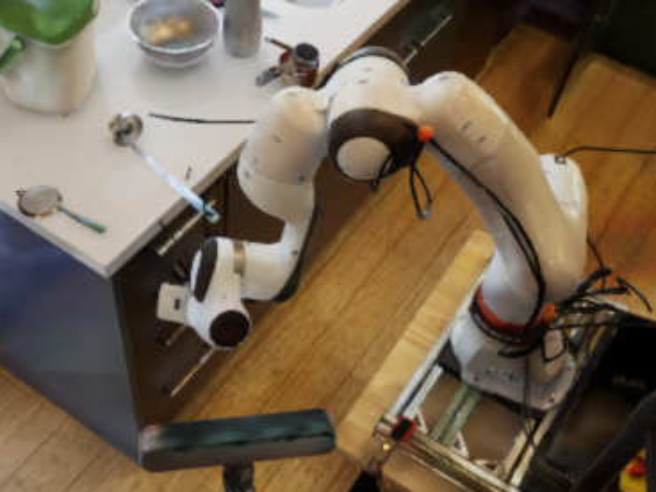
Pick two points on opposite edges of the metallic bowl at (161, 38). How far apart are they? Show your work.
True size: about 19.6 cm
Edge pixels: (126, 29), (221, 29)
Size in pixels = 221 - 126 = 95 px
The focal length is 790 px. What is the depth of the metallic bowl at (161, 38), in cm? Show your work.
Depth = focal length * true size / size in pixels = 790 * 19.6 / 95 = 163.0 cm
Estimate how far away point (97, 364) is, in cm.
176.1
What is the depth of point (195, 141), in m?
1.535
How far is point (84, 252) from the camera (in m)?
1.356
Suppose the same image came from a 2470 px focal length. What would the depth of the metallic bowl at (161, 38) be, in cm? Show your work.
Depth = focal length * true size / size in pixels = 2470 * 19.6 / 95 = 509.6 cm
